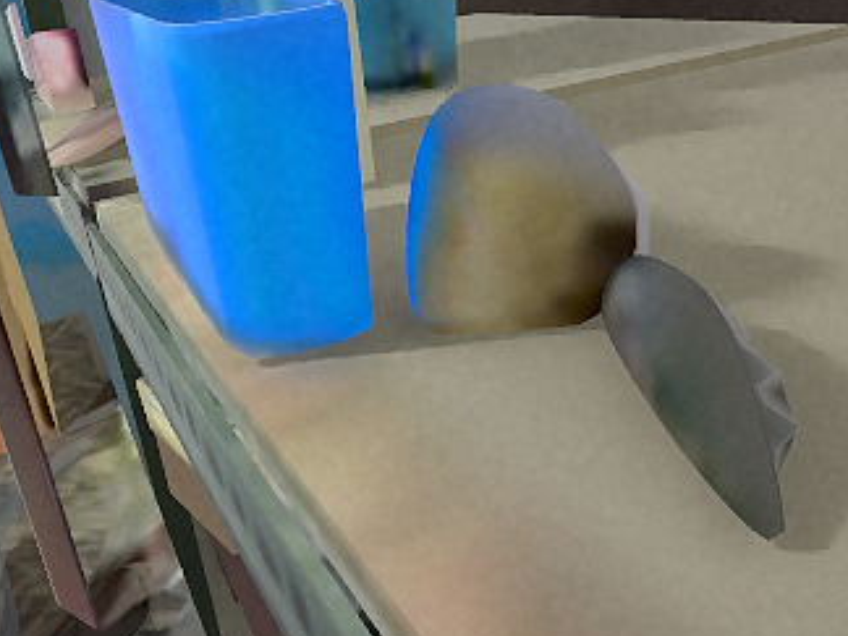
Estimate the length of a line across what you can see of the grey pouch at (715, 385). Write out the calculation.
Physical span ≈ 1.7 cm
Endpoints: (665, 426), (756, 353)
Span in the image = √((756 - 665)² + (426 - 353)²) = 117 px
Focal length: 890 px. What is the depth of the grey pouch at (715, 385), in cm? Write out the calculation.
Depth = focal length · physical span / span in the image = 890 · 1.7 / 117 = 12.9 cm
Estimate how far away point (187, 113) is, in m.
0.161
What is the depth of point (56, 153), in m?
0.409
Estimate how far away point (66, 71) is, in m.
0.550
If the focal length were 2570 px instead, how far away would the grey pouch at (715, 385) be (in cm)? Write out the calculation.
Depth = focal length · physical span / span in the image = 2570 · 1.7 / 117 = 37.3 cm
